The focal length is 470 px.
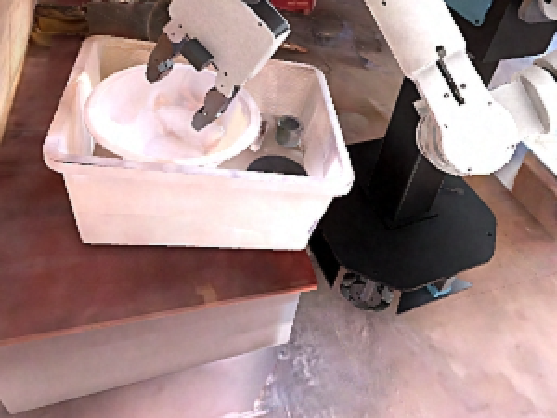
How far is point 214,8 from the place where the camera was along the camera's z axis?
1.986ft

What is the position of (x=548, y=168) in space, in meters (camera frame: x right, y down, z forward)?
(0.970, -0.143, 1.622)

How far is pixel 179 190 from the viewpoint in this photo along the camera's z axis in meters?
0.903

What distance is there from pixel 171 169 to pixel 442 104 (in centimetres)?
50.1

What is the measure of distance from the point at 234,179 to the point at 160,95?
0.389m

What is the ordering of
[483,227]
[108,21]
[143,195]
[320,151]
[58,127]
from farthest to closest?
1. [108,21]
2. [483,227]
3. [320,151]
4. [143,195]
5. [58,127]

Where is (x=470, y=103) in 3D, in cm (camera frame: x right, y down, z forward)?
(21.0, -11.4, 48.9)

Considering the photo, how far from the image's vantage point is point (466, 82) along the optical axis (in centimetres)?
48.6

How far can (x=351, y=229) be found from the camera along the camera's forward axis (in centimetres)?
127.1

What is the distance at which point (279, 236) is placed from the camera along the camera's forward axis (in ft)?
3.499

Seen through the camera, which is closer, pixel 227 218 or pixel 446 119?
pixel 446 119

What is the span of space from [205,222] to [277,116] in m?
0.402

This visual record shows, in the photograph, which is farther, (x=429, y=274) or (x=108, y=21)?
(x=108, y=21)

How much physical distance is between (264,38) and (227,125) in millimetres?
521

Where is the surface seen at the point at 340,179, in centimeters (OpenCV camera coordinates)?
(12.2, -5.8, 91.0)

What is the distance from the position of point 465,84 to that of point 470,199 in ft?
3.220

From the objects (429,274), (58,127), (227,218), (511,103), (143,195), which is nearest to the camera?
(511,103)

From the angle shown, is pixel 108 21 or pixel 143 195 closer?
pixel 143 195

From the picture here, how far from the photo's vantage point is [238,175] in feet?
2.816

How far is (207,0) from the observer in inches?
23.80

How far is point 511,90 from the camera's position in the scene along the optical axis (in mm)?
537

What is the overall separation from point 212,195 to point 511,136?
0.579 metres

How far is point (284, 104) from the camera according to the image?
123.6 centimetres
